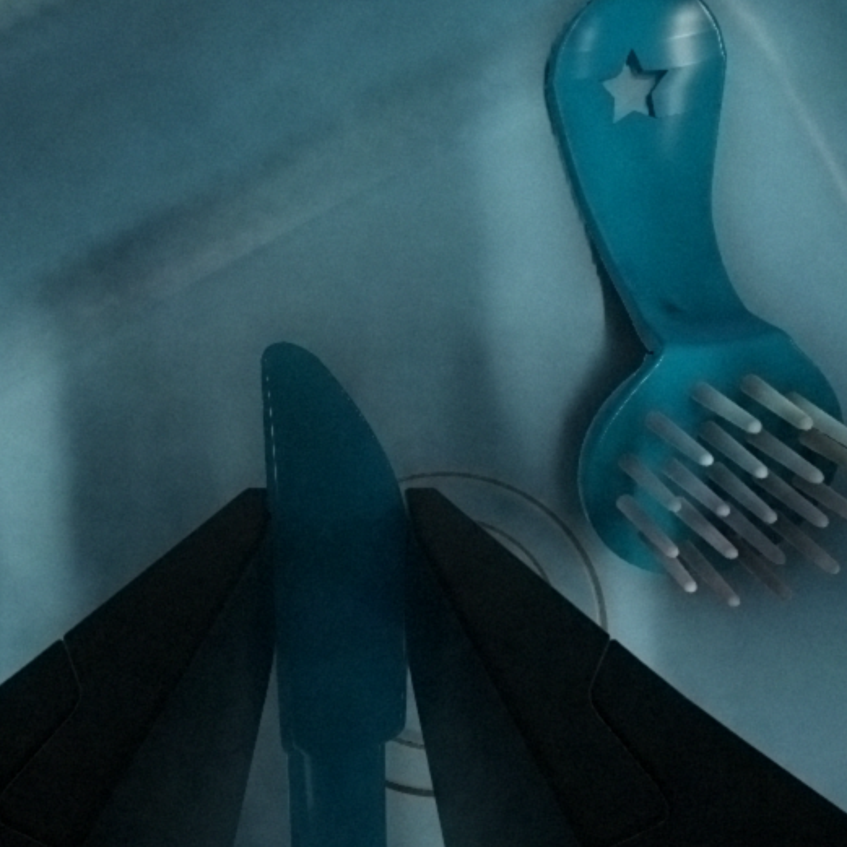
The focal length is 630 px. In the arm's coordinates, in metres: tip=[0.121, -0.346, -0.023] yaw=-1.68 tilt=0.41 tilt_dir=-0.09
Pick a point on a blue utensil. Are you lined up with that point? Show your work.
Blue utensil: at (740, 449)
Going straight down, the gripper lands at: (336, 492)
Error right in the image ≈ 0.054 m
Error up in the image ≈ 0.010 m
Image right, in the arm's axes = (cos(yaw), sin(yaw)) = (cos(-1.68), sin(-1.68)) = (-0.109, -0.994)
Image up, in the arm's axes = (-sin(yaw), cos(yaw)) = (0.994, -0.109)
Move = error right × image right + error up × image up = 0.054 × (-0.109, -0.994) + 0.010 × (0.994, -0.109) = (0.004, -0.055) m
Goal = tip + move = (0.121, -0.346) + (0.004, -0.055) = (0.125, -0.401) m
Distance to move = √(0.004² + (-0.055)²) = 0.055 m
Lined up (within 0.02 m)? 0.055 ≥ 0.02, so no
